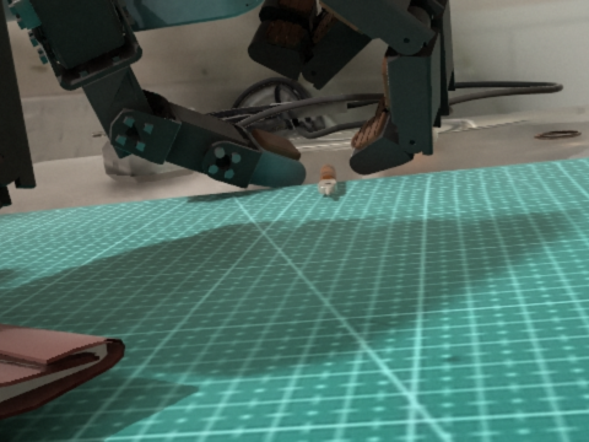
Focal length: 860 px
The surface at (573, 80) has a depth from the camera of 63 cm.
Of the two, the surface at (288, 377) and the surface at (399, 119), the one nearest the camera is the surface at (288, 377).
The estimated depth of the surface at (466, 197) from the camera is 28 cm.
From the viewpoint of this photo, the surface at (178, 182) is 44 cm away.
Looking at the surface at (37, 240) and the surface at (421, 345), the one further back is the surface at (37, 240).
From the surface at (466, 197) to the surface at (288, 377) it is 16 cm.
